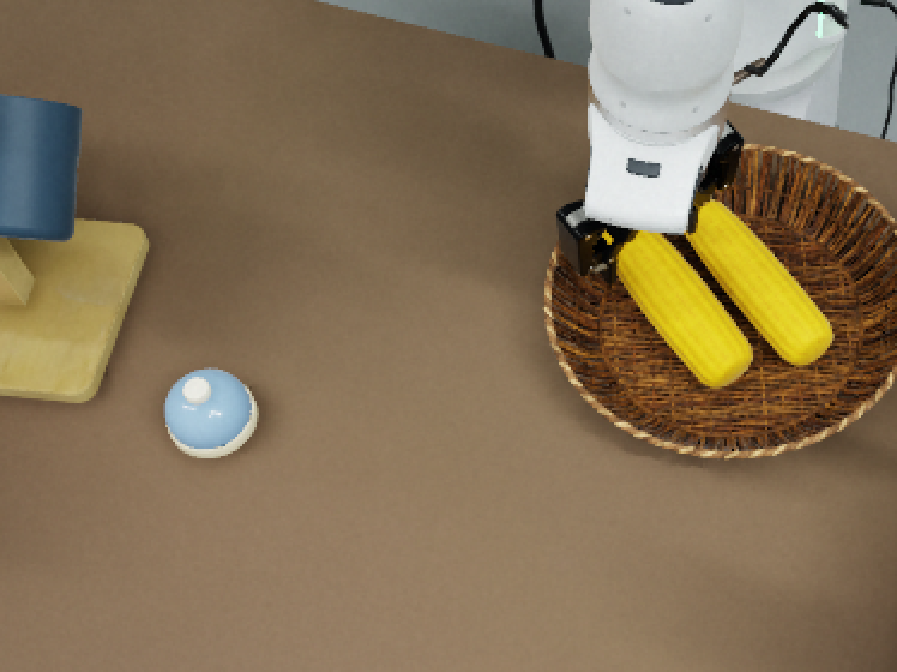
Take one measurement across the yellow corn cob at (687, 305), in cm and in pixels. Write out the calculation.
Physical span ≈ 4.9 cm
Edges: (657, 330), (709, 288)
Span in the image = √((709 − 657)² + (330 − 288)²) = 67 px
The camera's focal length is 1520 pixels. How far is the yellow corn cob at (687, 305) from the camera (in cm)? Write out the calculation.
Depth = focal length × physical span / span in the image = 1520 × 4.9 / 67 = 111.2 cm
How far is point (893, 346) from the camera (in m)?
1.11
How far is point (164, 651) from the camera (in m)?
1.05
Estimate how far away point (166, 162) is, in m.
1.27
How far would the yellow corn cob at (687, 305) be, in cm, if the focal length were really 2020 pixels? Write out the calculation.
Depth = focal length × physical span / span in the image = 2020 × 4.9 / 67 = 147.7 cm
